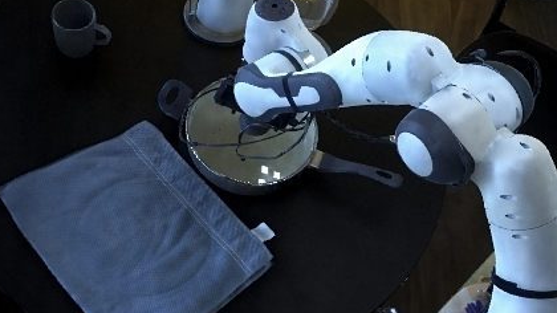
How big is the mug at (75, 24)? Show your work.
Real span ≈ 12.2 cm
Endpoints: (62, 0), (90, 51)
Span in pixels = sqrt((90 - 62)^2 + (51 - 0)^2) = 58 px
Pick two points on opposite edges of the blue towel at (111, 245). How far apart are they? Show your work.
Real span ≈ 34.2 cm
Endpoints: (62, 286), (198, 175)
Span in pixels = sqrt((198 - 62)^2 + (286 - 175)^2) = 176 px
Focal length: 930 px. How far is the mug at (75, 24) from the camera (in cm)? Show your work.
Distance from the camera = focal length * real span / span in pixels = 930 * 12.2 / 58 = 195.6 cm
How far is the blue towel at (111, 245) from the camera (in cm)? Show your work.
Distance from the camera = focal length * real span / span in pixels = 930 * 34.2 / 176 = 180.7 cm
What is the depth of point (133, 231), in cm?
179.2
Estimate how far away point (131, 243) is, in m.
1.779
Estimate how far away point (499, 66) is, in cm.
131.9
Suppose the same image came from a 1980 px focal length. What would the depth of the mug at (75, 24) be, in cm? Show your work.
Distance from the camera = focal length * real span / span in pixels = 1980 * 12.2 / 58 = 416.5 cm
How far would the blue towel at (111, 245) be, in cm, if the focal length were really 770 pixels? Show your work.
Distance from the camera = focal length * real span / span in pixels = 770 * 34.2 / 176 = 149.6 cm
